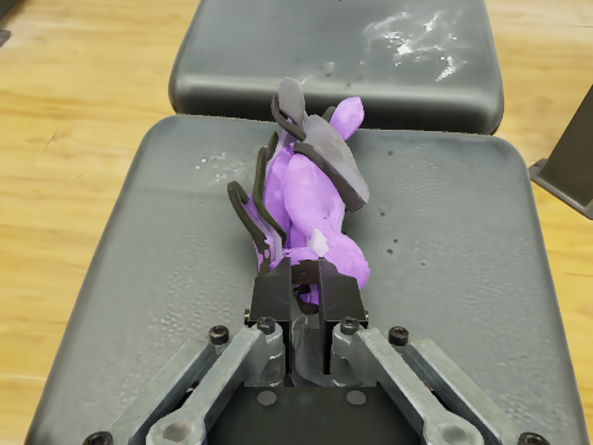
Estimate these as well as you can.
In this image, the depth of the surface at (69, 415) is roughly 7.4 inches.
Comparing the surface at (329, 22) with the surface at (274, 338), the nearer to the camera is the surface at (274, 338).
The surface at (436, 234) is farther from the camera than the surface at (179, 351) by 5.0 inches.
Of the surface at (419, 165) and the surface at (137, 360), the lower depth value goes to the surface at (137, 360).
Between the surface at (179, 351) and the surface at (69, 415), the distance is 4.5 inches.
Taking depth into account, the surface at (137, 360) and the surface at (329, 22) are 10.6 inches apart.
